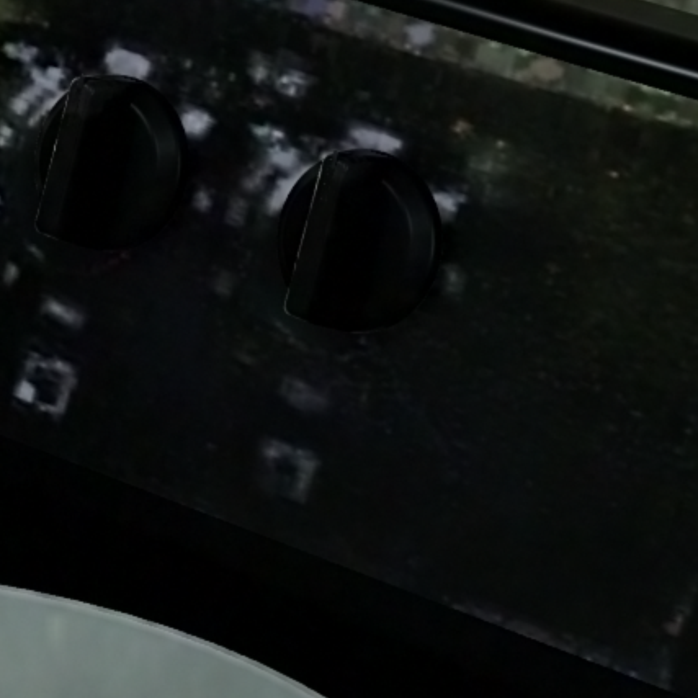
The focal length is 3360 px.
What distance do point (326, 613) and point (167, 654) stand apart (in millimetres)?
49

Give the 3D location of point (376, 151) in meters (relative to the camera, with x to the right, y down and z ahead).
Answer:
(0.007, -0.047, 0.805)

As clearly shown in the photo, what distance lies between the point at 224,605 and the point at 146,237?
9.7 cm

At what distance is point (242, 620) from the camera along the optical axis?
33.84 inches

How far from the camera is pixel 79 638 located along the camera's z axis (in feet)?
2.595

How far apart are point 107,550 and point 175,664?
0.082m

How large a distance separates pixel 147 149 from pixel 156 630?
12.3 cm

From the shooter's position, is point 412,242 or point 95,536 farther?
point 95,536

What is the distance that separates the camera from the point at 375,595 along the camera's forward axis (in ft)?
2.650

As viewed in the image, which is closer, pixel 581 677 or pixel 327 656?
pixel 581 677

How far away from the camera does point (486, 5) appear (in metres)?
0.796

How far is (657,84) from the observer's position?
30.47 inches

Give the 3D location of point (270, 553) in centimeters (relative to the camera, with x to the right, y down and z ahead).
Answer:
(-1.9, 5.0, 82.1)

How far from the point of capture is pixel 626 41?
2.558ft

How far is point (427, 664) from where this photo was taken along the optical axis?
2.642 feet

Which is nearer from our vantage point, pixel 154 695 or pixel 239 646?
pixel 154 695

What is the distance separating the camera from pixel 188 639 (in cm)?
78.1

